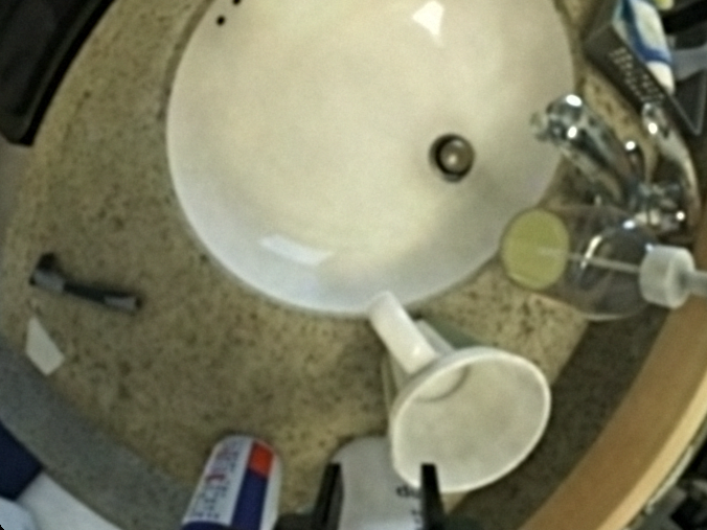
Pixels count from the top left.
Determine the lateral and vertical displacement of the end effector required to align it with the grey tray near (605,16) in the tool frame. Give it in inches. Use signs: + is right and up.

(8, 12)

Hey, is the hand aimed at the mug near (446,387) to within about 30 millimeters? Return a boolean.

false

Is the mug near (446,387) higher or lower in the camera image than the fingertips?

higher

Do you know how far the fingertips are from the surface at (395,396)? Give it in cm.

5

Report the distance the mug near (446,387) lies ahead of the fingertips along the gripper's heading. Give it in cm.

13

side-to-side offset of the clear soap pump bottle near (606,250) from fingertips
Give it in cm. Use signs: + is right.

11

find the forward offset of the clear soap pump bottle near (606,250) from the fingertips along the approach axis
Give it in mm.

39

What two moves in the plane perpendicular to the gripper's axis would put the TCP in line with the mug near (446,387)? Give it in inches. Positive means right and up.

(2, -1)

